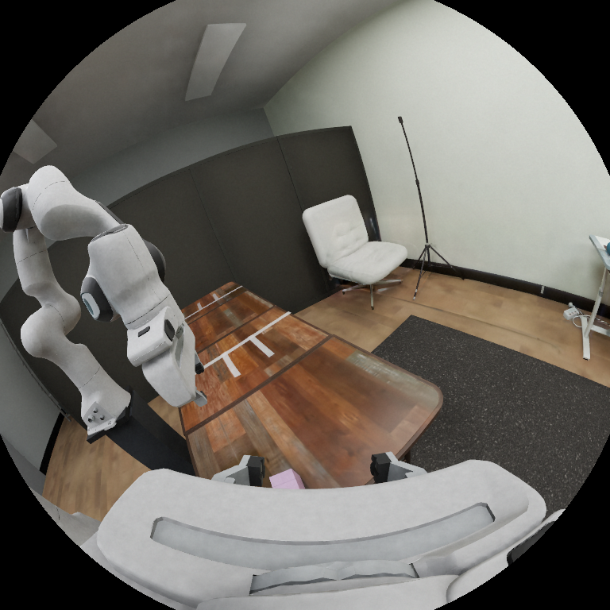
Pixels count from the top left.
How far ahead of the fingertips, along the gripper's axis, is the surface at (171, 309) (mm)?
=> The fingertips would draw even with the surface at (171, 309) after a forward move of 131 mm.
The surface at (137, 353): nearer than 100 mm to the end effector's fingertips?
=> no
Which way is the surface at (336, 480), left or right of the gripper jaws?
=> Relative to the end effector, the surface at (336, 480) falls on the right.
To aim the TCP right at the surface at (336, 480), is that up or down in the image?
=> Per the wrist feed, pointing the jaws at the surface at (336, 480) needs a move down.
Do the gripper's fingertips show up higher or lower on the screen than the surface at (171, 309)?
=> The gripper's fingertips are lower in the shot.
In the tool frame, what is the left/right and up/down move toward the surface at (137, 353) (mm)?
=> The alignment correction needed for the surface at (137, 353) in the tool frame is 211 mm left and 66 mm up.
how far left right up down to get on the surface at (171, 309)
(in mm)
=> The end effector points straight at the surface at (171, 309) after shifting 196 mm left and 124 mm up.
